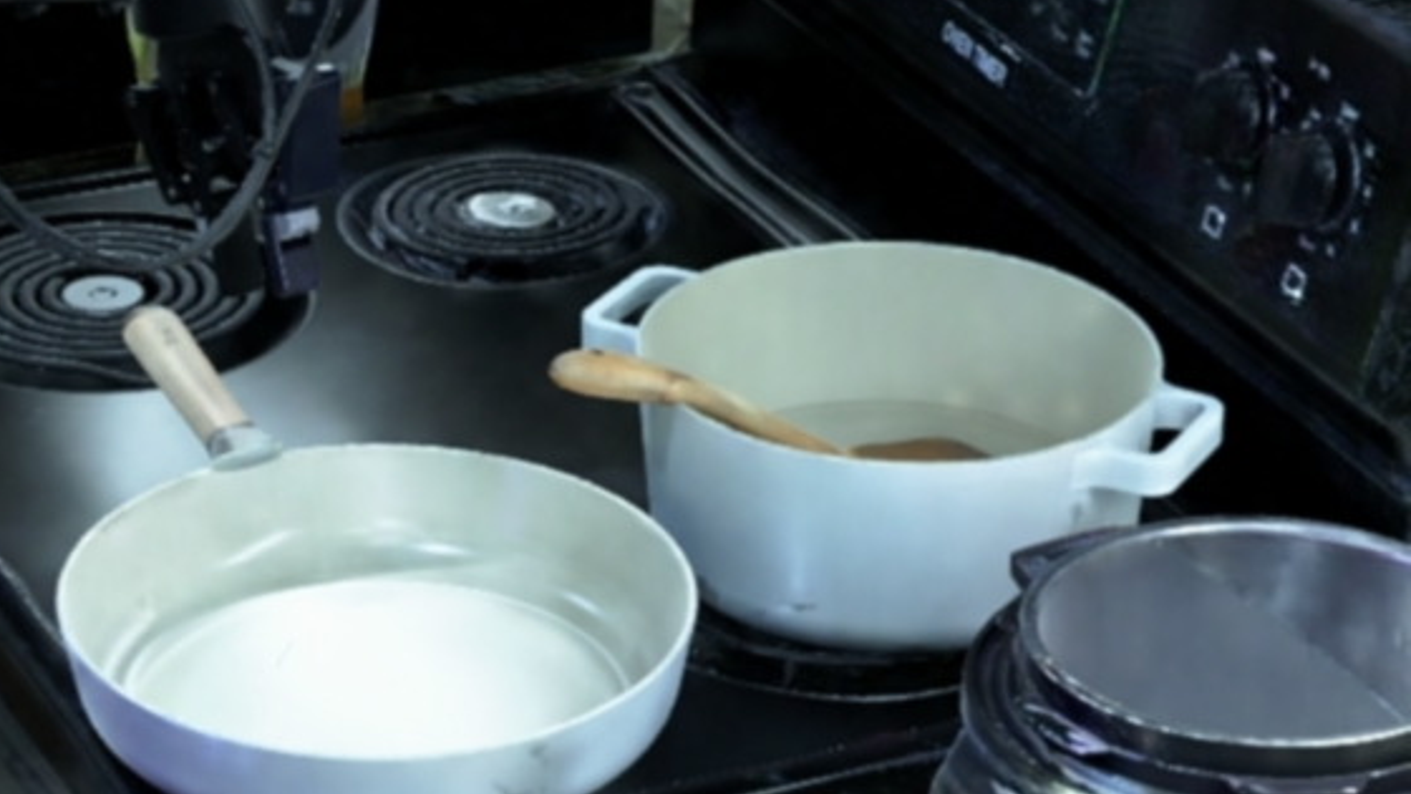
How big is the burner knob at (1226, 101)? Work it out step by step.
Actual size ≈ 4.4 cm
Edges: (1212, 158), (1235, 68)
Size in the image = sqrt((1235 - 1212)^2 + (158 - 68)^2) = 93 px
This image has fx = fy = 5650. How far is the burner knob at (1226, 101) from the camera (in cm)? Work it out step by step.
Depth = focal length * actual size / size in the image = 5650 * 4.4 / 93 = 267.3 cm
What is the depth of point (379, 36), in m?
3.307
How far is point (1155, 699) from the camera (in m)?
2.427
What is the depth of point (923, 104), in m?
2.983
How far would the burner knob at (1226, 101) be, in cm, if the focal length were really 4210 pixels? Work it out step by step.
Depth = focal length * actual size / size in the image = 4210 * 4.4 / 93 = 199.2 cm
